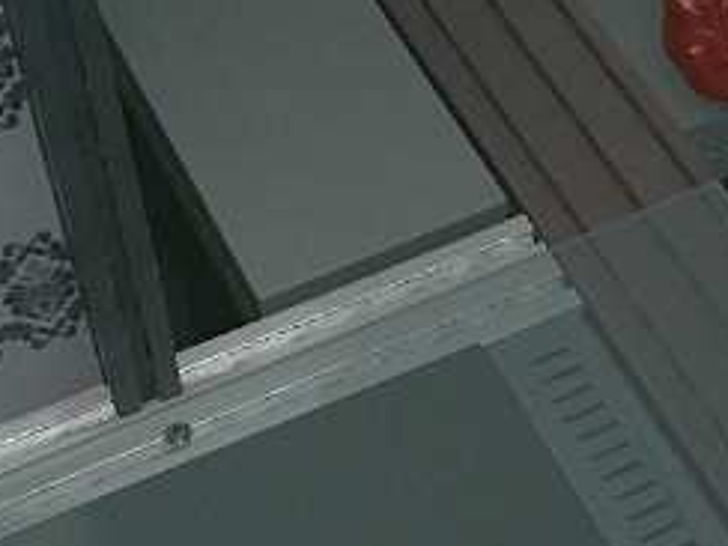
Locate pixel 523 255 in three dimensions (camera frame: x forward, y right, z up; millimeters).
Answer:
(1012, 73, 8)

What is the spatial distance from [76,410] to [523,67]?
0.950 feet

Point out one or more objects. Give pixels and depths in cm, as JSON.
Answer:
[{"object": "red packet", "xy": [699, 37], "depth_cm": 104.5}]

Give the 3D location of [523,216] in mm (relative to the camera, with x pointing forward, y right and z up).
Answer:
(1026, 75, 26)

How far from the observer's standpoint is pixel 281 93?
108.8cm

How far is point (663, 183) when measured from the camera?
1033 mm

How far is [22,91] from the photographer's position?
83.8 centimetres

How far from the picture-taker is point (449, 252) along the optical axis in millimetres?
1016

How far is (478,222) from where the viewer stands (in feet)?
3.41

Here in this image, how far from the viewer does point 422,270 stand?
101.0cm

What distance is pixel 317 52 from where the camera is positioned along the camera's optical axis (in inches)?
43.49

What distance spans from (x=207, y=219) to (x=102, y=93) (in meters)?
0.24

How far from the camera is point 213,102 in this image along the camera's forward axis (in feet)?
3.57
